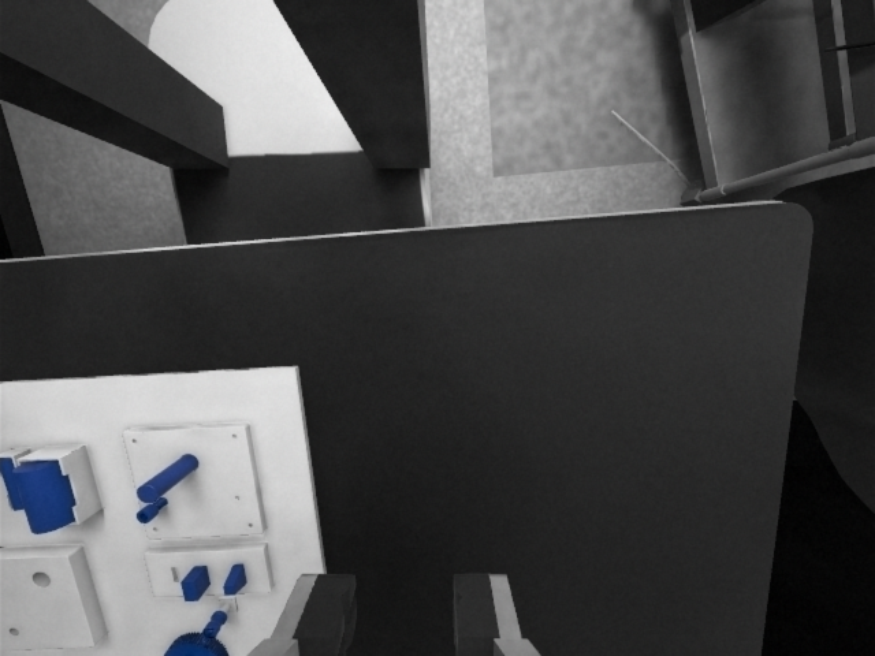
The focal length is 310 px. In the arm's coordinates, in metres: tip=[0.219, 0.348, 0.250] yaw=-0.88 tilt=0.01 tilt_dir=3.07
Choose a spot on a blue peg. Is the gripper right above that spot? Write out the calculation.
Blue peg: at (151, 488)
Spot straight below the gripper: (427, 375)
Offset right in the picture ≈ -0.211 m
Offset up in the picture ≈ -0.073 m
Picture right, in the arm's axes = (cos(yaw), sin(yaw)) = (cos(-0.88), sin(-0.88)) = (0.637, -0.771)
Picture up, in the arm's axes = (-sin(yaw), cos(yaw)) = (0.771, 0.637)
Move = offset right × picture right + offset up × picture up = -0.211 × (0.637, -0.771) + (-0.073) × (0.771, 0.637) = (-0.191, 0.116) m
Target = tip + move = (0.219, 0.348) + (-0.191, 0.116) = (0.028, 0.464) m
Distance to move = √((-0.191)² + 0.116²) = 0.223 m
Lined up (within 0.02 m)? 0.223 ≥ 0.02, so no
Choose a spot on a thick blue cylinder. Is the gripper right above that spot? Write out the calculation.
Thick blue cylinder: at (43, 514)
Spot straight below the gripper: (427, 375)
Offset right in the picture ≈ -0.325 m
Offset up in the picture ≈ -0.110 m
Picture right, in the arm's axes = (cos(yaw), sin(yaw)) = (cos(-0.88), sin(-0.88)) = (0.637, -0.771)
Picture up, in the arm's axes = (-sin(yaw), cos(yaw)) = (0.771, 0.637)
Move = offset right × picture right + offset up × picture up = -0.325 × (0.637, -0.771) + (-0.110) × (0.771, 0.637) = (-0.292, 0.181) m
Target = tip + move = (0.219, 0.348) + (-0.292, 0.181) = (-0.073, 0.529) m
Distance to move = √((-0.292)² + 0.181²) = 0.344 m
Lined up (within 0.02 m)? 0.344 ≥ 0.02, so no
